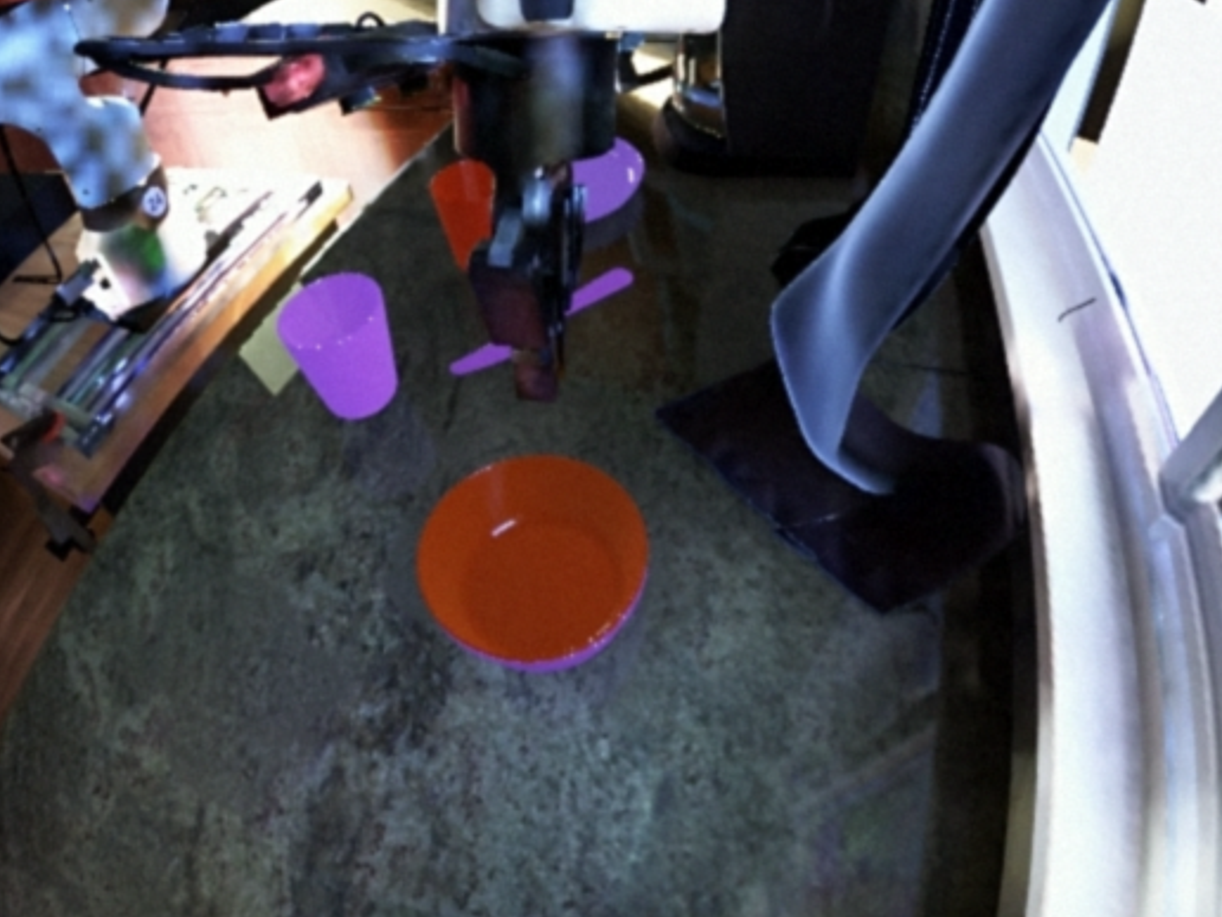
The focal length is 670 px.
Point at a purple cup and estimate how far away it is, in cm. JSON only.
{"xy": [320, 318], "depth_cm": 44.6}
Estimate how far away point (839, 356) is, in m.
0.336
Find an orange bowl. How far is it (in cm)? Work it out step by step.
Location: (574, 565)
Edges: (435, 509), (629, 606)
Size in pixels = sqrt((629 - 435)^2 + (606 - 509)^2) = 217 px
True size: about 11.7 cm
Distance = focal length * true size / size in pixels = 670 * 11.7 / 217 = 36.1 cm
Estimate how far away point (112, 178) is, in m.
0.539
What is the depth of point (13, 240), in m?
0.768
